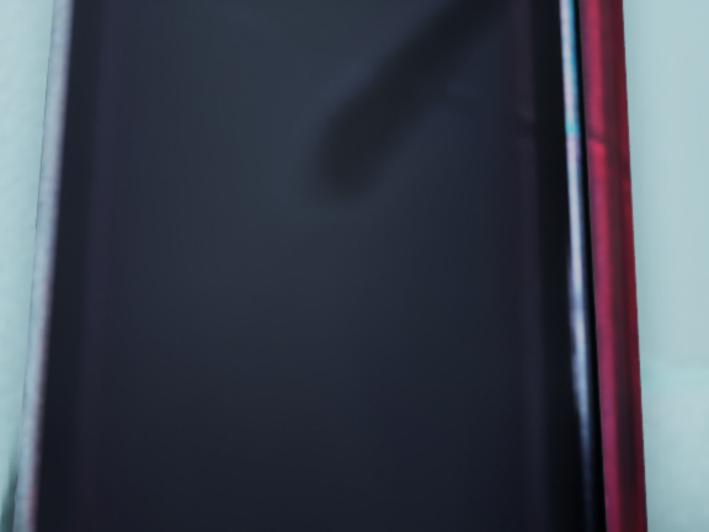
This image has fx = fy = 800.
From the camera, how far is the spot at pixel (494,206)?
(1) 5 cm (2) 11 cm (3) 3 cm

2

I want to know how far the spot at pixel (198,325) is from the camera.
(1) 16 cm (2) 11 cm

2

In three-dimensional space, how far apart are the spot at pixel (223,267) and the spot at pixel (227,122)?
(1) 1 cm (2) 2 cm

2

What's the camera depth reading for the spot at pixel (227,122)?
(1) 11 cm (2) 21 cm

1

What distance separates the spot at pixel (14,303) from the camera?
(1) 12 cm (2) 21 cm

1

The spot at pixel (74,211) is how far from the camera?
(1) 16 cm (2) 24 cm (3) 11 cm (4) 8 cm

3

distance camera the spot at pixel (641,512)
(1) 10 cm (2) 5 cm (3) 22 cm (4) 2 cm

1

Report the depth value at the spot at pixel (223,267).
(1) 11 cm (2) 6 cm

1

